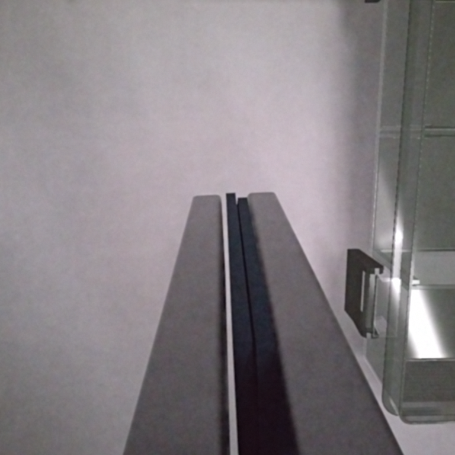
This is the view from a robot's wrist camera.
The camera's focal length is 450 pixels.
The left/right displacement of pixel (22, 116) relative to the tool tip is eight centimetres left.
In the pointing direction, the distance still to close between the jaws and pixel (22, 116) is eight centimetres.
The side of the gripper that pixel (89, 292) is on is the left.
Pixel (146, 207) sits nine centimetres from the gripper's fingertips.
